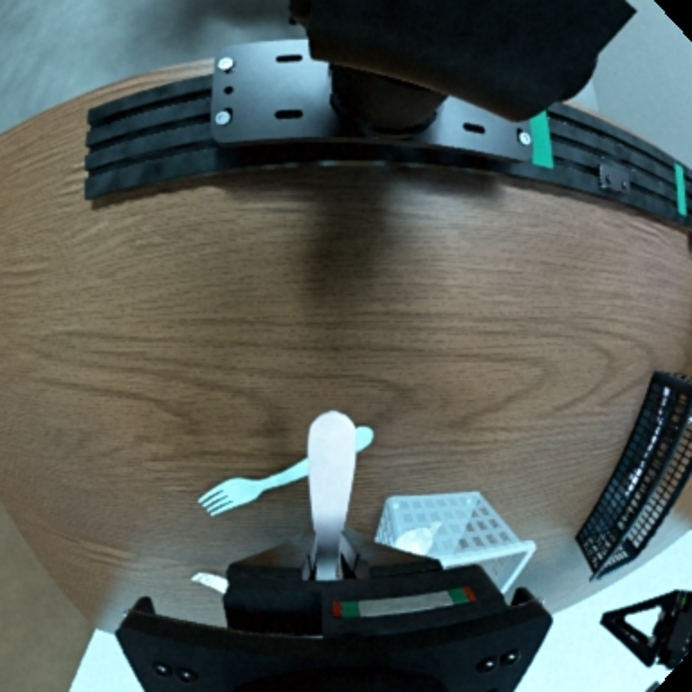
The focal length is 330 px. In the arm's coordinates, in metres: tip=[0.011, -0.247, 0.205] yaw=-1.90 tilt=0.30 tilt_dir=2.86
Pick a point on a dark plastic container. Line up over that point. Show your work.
Dark plastic container: at (676, 390)
Where the gripper would land: (321, 426)
Offset right in the image ≈ 0.389 m
Offset up in the image ≈ 0.026 m
Image right, in the arm's axes = (cos(yaw), sin(yaw)) = (cos(-1.90), sin(-1.90)) = (-0.323, -0.946)
Image up, in the arm's axes = (-sin(yaw), cos(yaw)) = (0.946, -0.323)
Move = offset right × image right + offset up × image up = 0.389 × (-0.323, -0.946) + 0.026 × (0.946, -0.323) = (-0.101, -0.376) m
Target = tip + move = (0.011, -0.247) + (-0.101, -0.376) = (-0.090, -0.623) m
Distance to move = √((-0.101)² + (-0.376)²) = 0.389 m
Already lined up (within 0.02 m)? 0.389 ≥ 0.02, so no
